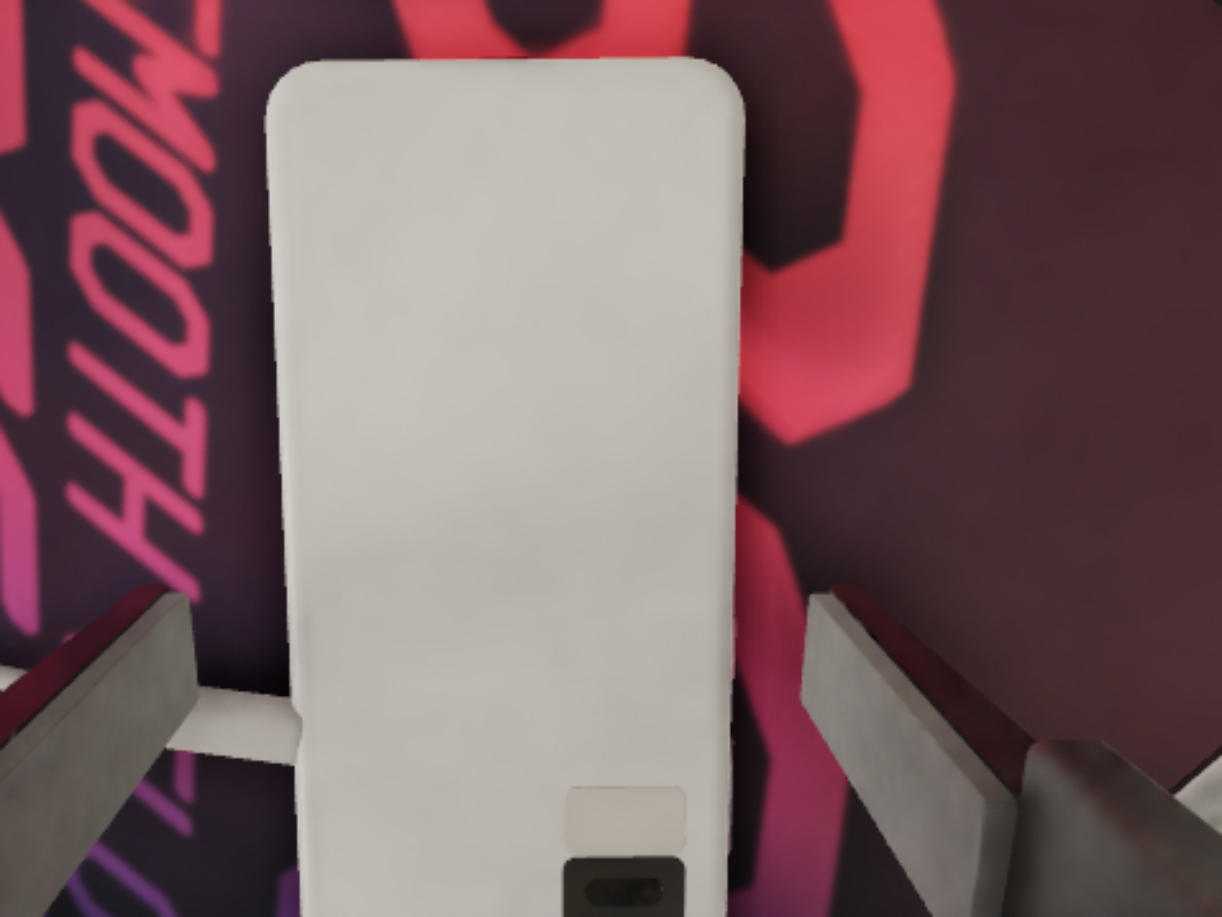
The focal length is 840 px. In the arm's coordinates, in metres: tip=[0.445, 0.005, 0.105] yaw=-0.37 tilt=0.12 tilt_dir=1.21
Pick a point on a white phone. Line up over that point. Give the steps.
White phone: at (480, 662)
Going straight down, the gripper lands at: (501, 623)
Gap right in the picture ≈ -0.003 m
Gap up in the picture ≈ -0.006 m
Picture right, in the arm's axes = (cos(yaw), sin(yaw)) = (cos(-0.37), sin(-0.37)) = (0.932, -0.362)
Picture up, in the arm's axes = (-sin(yaw), cos(yaw)) = (0.362, 0.932)
Move = gap right · picture right + gap up · picture up = -0.003 · (0.932, -0.362) + (-0.006) · (0.362, 0.932) = (-0.005, -0.005) m
New position = tip + move = (0.445, 0.005) + (-0.005, -0.005) = (0.440, 0.000) m
Length of the move = √((-0.005)² + (-0.005)²) = 0.007 m
Lined up to begin with (within 0.02 m)? 0.007 < 0.02, so yes
